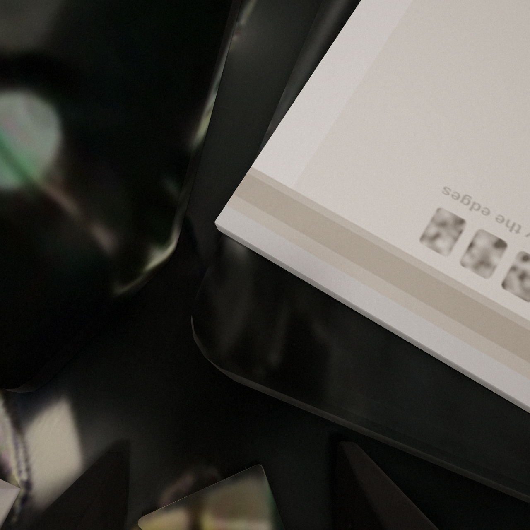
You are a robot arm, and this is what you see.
point (32,291) L/R of the gripper: Left.
TCP-closest point (203,304) or point (45,21): Point (203,304).
point (32,291) vertical offset from gripper line, end-effector frame: Up by 28 mm.
